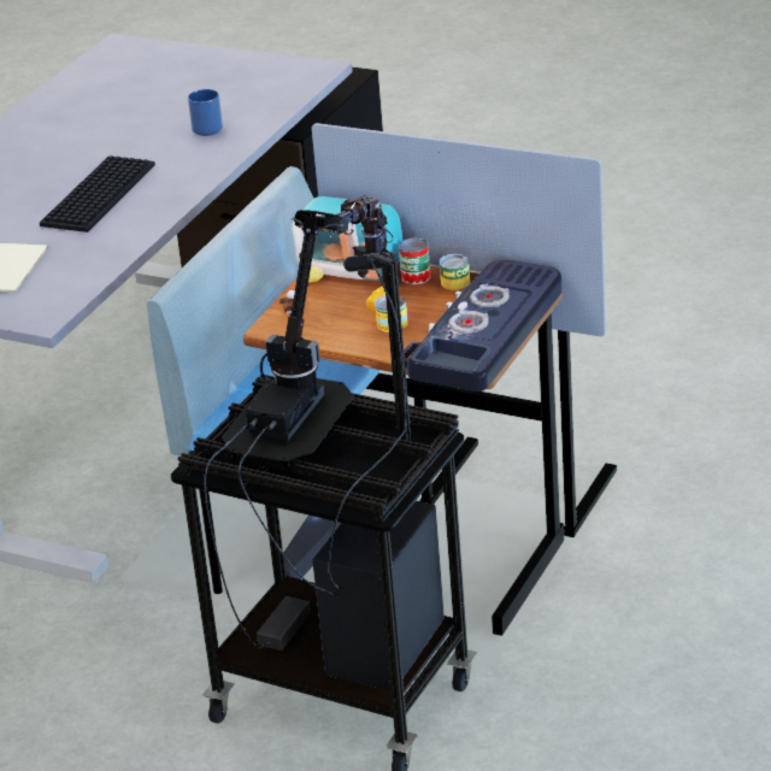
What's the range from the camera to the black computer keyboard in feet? Roughly 17.6 feet.
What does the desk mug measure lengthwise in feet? Roughly 0.4 feet.
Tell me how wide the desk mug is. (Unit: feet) Roughly 0.3 feet.
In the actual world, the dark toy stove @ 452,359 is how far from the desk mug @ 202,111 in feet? Roughly 4.2 feet.
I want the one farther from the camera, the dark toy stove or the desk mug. The desk mug.
